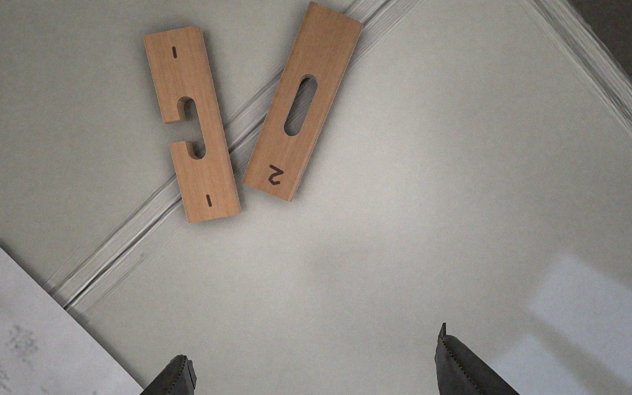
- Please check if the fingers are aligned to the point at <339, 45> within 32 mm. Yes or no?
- no
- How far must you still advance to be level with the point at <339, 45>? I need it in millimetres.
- Roughly 111 mm ahead of the tips.
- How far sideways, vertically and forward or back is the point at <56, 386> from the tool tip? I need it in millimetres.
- It's 145 mm left, 99 mm down and 61 mm forward.
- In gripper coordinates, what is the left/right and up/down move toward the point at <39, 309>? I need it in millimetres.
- Aligning the claw with the point at <39, 309> in the gripper's own frame takes 149 mm left and 55 mm down.
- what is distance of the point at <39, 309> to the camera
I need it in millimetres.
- Estimated at 186 mm.
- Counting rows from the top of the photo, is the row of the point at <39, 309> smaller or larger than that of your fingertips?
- The row number is smaller for the point at <39, 309>.
